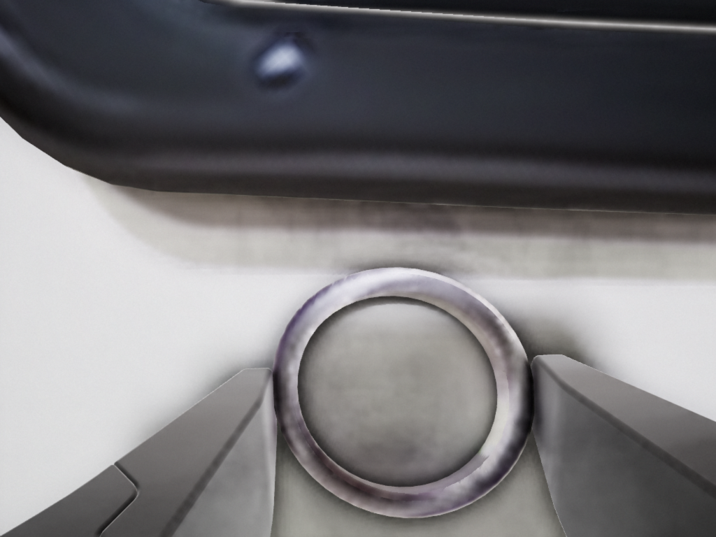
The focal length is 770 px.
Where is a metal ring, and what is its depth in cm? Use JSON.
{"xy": [425, 502], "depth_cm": 10.8}
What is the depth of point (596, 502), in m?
0.088
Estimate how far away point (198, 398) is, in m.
0.115
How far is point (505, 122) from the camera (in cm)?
8.4
